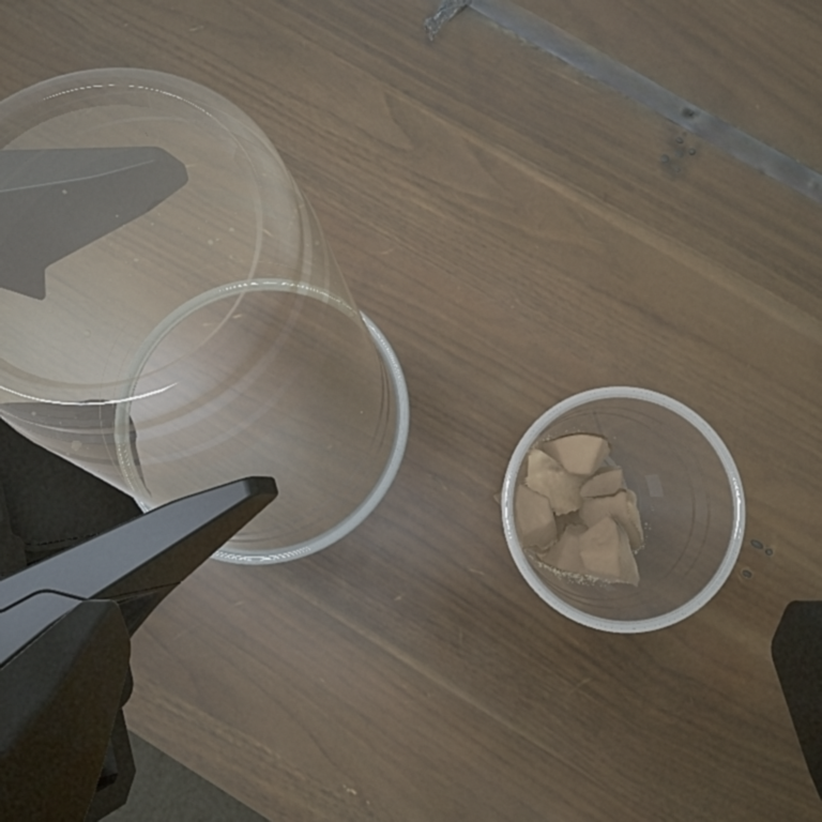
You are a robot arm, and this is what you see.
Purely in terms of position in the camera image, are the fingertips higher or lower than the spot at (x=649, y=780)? higher
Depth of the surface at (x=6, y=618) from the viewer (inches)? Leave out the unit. 4.9
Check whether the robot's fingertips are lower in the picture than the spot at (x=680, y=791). no
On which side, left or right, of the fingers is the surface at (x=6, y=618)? left
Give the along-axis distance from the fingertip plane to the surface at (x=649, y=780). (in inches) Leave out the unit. 5.7
